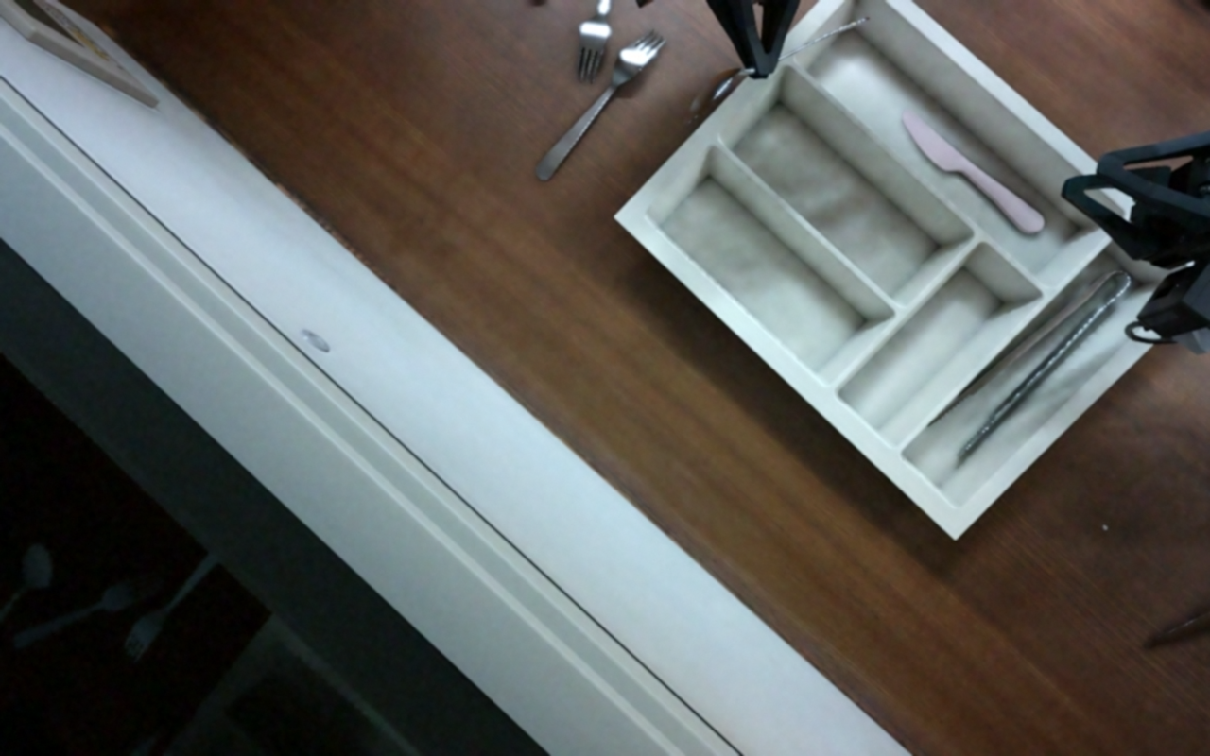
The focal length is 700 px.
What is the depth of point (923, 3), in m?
0.696
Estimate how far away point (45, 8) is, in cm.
58.1
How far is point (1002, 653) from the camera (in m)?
0.679
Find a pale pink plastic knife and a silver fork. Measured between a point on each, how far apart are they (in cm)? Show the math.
Pale pink plastic knife: at (1030, 222), depth ~ 67.3 cm
Silver fork: at (630, 56), depth ~ 70.1 cm
Difference across the image ~ 42.1 cm
Depth difference = 70.1 - 67.3 = 2.8 cm
Straight-line distance = sqrt(difference across the image**2 + depth difference**2) = sqrt(42.1**2 + 2.8**2) = 42.2 cm
